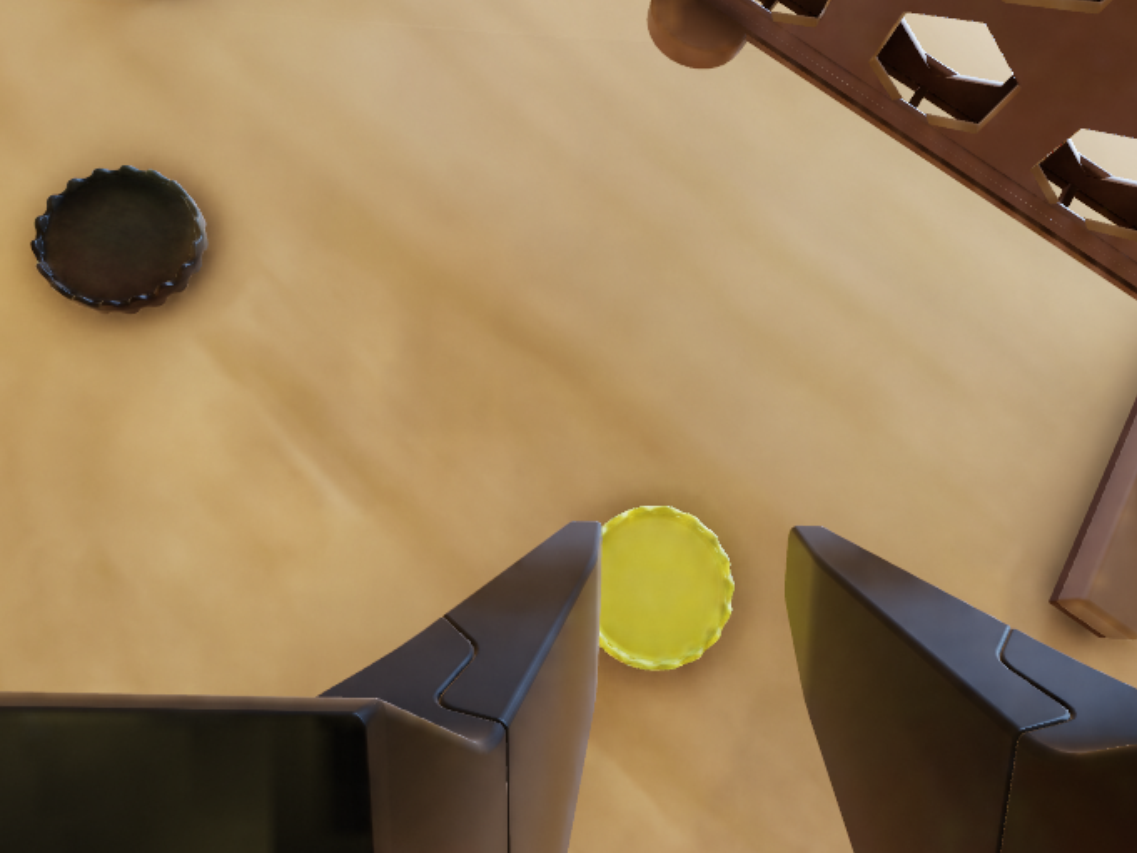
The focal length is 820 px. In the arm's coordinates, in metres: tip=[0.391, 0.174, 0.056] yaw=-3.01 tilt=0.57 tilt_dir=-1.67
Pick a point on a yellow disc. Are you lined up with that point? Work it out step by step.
Yellow disc: at (673, 575)
Spot straight below the gripper: (620, 579)
Offset right in the image ≈ 0.011 m
Offset up in the image ≈ 0.002 m
Image right, in the arm's axes = (cos(yaw), sin(yaw)) = (cos(-3.01), sin(-3.01)) = (-0.991, -0.131)
Image up, in the arm's axes = (-sin(yaw), cos(yaw)) = (0.131, -0.991)
Move = offset right × image right + offset up × image up = 0.011 × (-0.991, -0.131) + 0.002 × (0.131, -0.991) = (-0.011, -0.003) m
Target = tip + move = (0.391, 0.174) + (-0.011, -0.003) = (0.380, 0.171) m
Distance to move = √((-0.011)² + (-0.003)²) = 0.011 m
Lined up (within 0.02 m)? 0.011 < 0.02, so yes
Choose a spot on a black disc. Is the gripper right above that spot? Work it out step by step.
Black disc: at (121, 249)
Spot straight below the gripper: (620, 579)
Offset right in the image ≈ -0.108 m
Offset up in the image ≈ 0.064 m
Image right, in the arm's axes = (cos(yaw), sin(yaw)) = (cos(-3.01), sin(-3.01)) = (-0.991, -0.131)
Image up, in the arm's axes = (-sin(yaw), cos(yaw)) = (0.131, -0.991)
Move = offset right × image right + offset up × image up = -0.108 × (-0.991, -0.131) + 0.064 × (0.131, -0.991) = (0.115, -0.049) m
Target = tip + move = (0.391, 0.174) + (0.115, -0.049) = (0.506, 0.125) m
Distance to move = √(0.115² + (-0.049)²) = 0.125 m
Lined up (within 0.02 m)? 0.125 ≥ 0.02, so no
